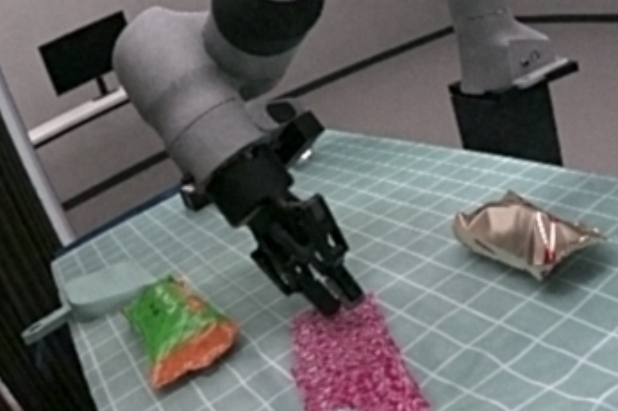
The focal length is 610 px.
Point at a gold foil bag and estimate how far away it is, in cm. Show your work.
Position in the image: (484, 229)
Endpoints: (514, 265), (540, 209)
Span in pixels = sqrt((540 - 514)**2 + (265 - 209)**2) = 62 px
Physical span ~ 5.8 cm
Distance = focal length * physical span / span in pixels = 610 * 5.8 / 62 = 57.1 cm
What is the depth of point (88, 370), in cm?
64.1
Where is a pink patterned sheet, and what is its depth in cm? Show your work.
Position in the image: (361, 383)
Endpoints: (301, 398), (401, 358)
Span in pixels = sqrt((401 - 301)**2 + (398 - 358)**2) = 108 px
Physical span ~ 8.9 cm
Distance = focal length * physical span / span in pixels = 610 * 8.9 / 108 = 50.3 cm
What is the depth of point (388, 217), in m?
0.772
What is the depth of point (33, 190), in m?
1.315
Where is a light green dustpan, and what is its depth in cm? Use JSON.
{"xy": [99, 288], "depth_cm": 78.4}
